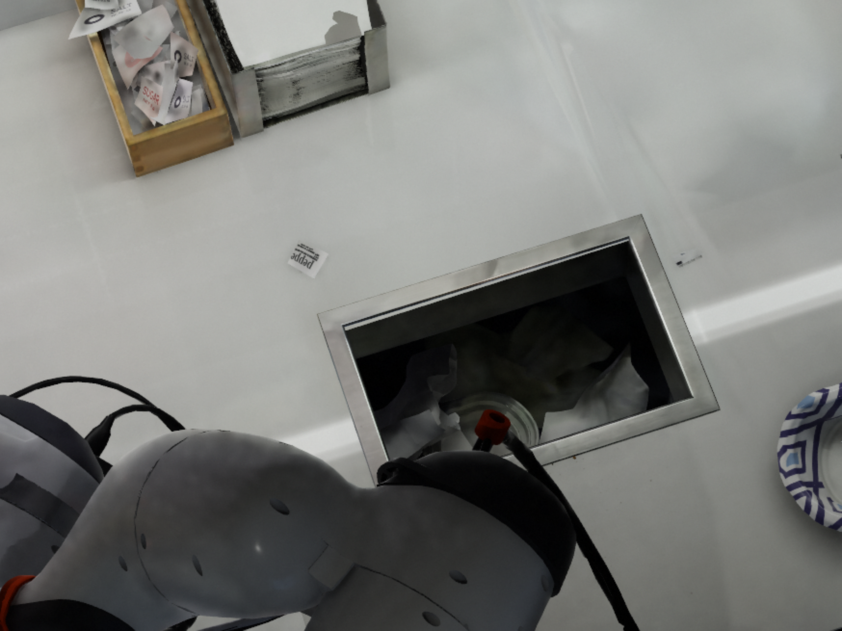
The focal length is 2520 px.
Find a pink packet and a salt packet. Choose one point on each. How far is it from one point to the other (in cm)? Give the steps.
Pink packet: at (119, 54), depth ~ 217.6 cm
Salt packet: at (96, 19), depth ~ 217.8 cm
Difference in the image plane ~ 3.6 cm
Depth difference = 217.8 - 217.6 = 0.2 cm
Total distance = sqrt(difference in the image plane**2 + depth difference**2) = sqrt(3.6**2 + 0.2**2) = 3.6 cm
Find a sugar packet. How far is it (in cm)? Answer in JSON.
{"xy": [146, 92], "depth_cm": 215.5}
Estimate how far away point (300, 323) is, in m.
2.120
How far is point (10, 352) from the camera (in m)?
2.122
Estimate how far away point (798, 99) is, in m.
2.185
